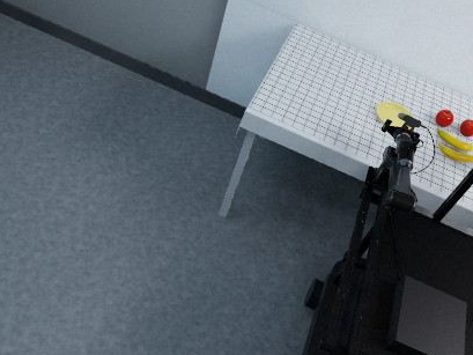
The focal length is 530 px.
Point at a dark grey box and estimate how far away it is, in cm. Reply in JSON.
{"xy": [434, 325], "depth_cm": 171.8}
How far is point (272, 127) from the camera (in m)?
2.21
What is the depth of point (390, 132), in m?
2.12
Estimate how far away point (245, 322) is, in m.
2.42
